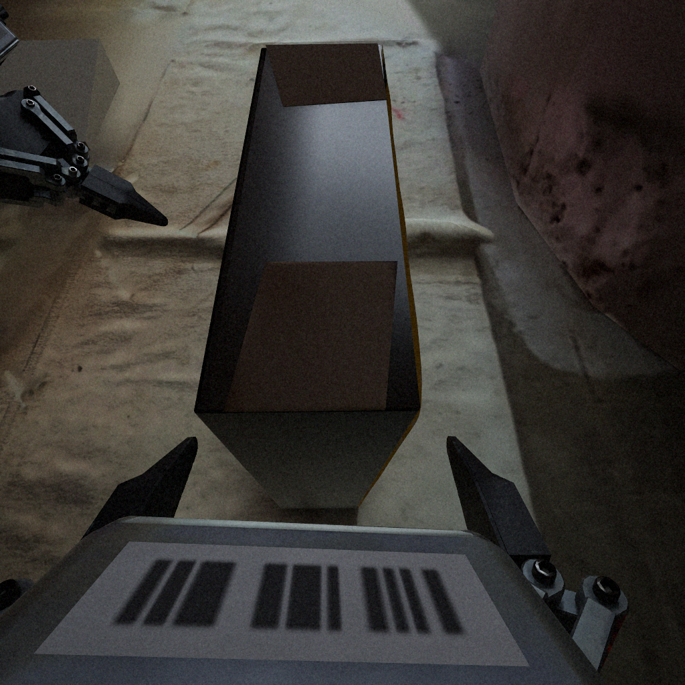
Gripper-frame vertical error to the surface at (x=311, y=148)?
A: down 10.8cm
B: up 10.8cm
B

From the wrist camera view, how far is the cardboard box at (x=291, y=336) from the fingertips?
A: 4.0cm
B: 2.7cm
A

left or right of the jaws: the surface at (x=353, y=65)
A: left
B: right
B

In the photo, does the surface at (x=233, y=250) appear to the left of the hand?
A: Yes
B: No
A

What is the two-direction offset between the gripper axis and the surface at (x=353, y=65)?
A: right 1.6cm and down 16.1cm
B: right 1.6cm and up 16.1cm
B

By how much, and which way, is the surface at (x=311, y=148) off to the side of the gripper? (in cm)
left 1.0cm

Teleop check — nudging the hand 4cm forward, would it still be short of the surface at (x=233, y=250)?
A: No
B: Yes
B

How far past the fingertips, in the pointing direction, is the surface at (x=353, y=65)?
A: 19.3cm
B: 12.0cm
A

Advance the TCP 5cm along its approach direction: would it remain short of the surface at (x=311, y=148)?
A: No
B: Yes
B

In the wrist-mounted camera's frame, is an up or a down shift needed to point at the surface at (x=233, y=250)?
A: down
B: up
B

